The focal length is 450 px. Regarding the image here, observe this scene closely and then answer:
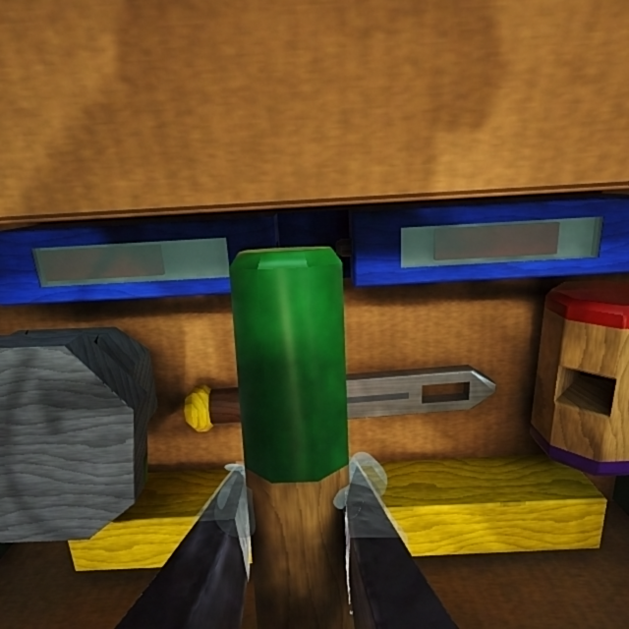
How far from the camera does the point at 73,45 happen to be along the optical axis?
0.091 meters

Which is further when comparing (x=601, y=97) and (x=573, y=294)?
(x=573, y=294)

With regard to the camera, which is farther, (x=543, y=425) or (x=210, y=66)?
(x=543, y=425)

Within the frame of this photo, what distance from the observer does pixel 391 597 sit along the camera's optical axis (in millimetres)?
70

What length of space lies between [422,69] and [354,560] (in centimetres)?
9.7

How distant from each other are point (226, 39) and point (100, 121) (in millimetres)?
33

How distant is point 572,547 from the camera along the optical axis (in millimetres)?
196

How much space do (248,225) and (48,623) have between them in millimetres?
179

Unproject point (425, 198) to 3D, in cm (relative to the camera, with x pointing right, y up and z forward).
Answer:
(2.7, 2.8, 10.9)

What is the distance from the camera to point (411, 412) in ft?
0.672

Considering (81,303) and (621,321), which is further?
(81,303)

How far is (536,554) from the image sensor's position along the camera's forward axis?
7.91 inches

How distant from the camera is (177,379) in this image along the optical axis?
0.209m

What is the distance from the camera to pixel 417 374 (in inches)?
7.87

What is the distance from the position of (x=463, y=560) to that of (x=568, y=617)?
0.042m

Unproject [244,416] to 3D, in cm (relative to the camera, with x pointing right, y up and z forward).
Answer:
(-1.4, -2.1, 9.2)

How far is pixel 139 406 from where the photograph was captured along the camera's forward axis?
0.499ft
